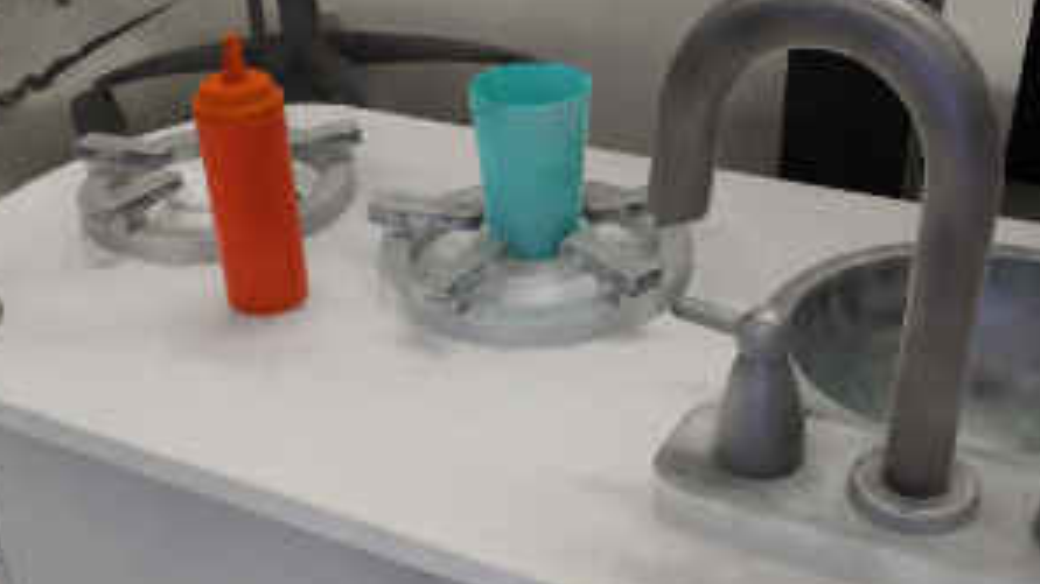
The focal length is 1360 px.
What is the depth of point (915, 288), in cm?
36.8
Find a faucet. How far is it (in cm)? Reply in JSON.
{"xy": [971, 201], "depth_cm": 34.6}
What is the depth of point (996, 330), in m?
0.57
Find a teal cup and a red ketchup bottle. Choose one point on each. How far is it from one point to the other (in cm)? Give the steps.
Teal cup: pixel (516, 162), depth ≈ 52.7 cm
Red ketchup bottle: pixel (267, 194), depth ≈ 52.5 cm
Offset in the image plane ≈ 9.7 cm
Depth offset = 52.7 - 52.5 = 0.2 cm
Distance = √(offset in the image plane² + depth offset²) = √(9.7² + 0.2²) = 9.7 cm
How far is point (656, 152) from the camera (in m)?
0.40
